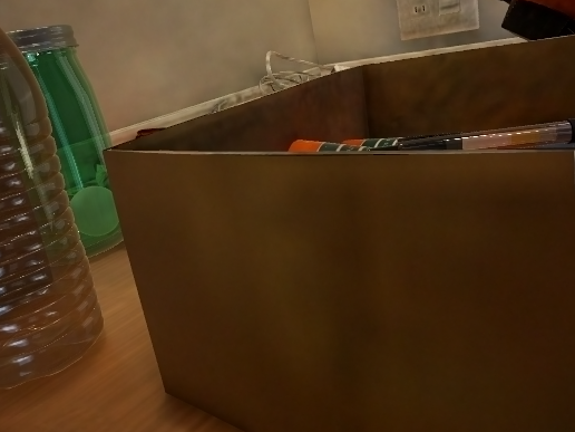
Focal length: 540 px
Say which is nearer to the lens: the spot at pixel 452,28 or the tangled cables at 278,84. Tell me briefly.
Going with the tangled cables at 278,84.
Work out whether the spot at pixel 265,431 or the spot at pixel 177,3 is the more distant one. Tell me briefly.
It would be the spot at pixel 177,3.
I wonder if the spot at pixel 395,422 is further away from the camera than the spot at pixel 164,348. (yes/no)
no
Which has the larger depth value, the spot at pixel 392,428 or the spot at pixel 348,27? Tell me briefly.
The spot at pixel 348,27, it's more distant.
Tell me how far it is between the spot at pixel 395,422 and the tangled cables at 278,84. Round it. Tell me briefly.
roughly 0.60 metres
Straight-line distance, the spot at pixel 265,431 to the spot at pixel 392,428? Round it. Tell me briefly.
That's roughly 0.06 metres.
Please determine how far apart the spot at pixel 164,348 and the spot at pixel 452,28 are. Round it. Tell me briefly.
roughly 0.74 metres
